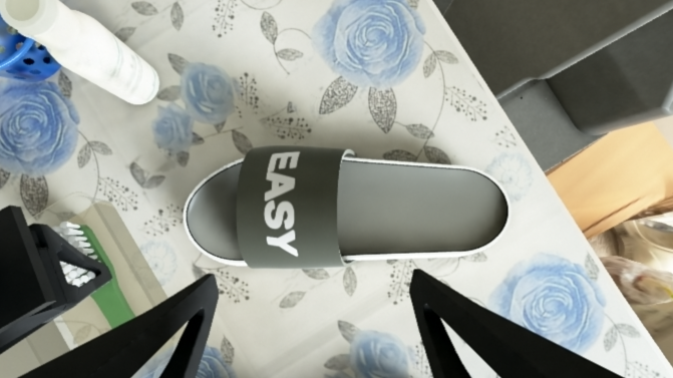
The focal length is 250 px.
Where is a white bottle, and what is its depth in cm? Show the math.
Position in the image: (112, 66)
Edge pixels: (93, 82), (121, 41)
Apparent span = sqrt((121 - 93)^2 + (82 - 41)^2) = 50 px
Actual span ≈ 4.1 cm
Distance from the camera = focal length * actual span / apparent span = 250 * 4.1 / 50 = 20.5 cm
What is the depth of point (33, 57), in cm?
22.8
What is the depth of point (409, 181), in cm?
22.4
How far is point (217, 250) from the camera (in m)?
0.221
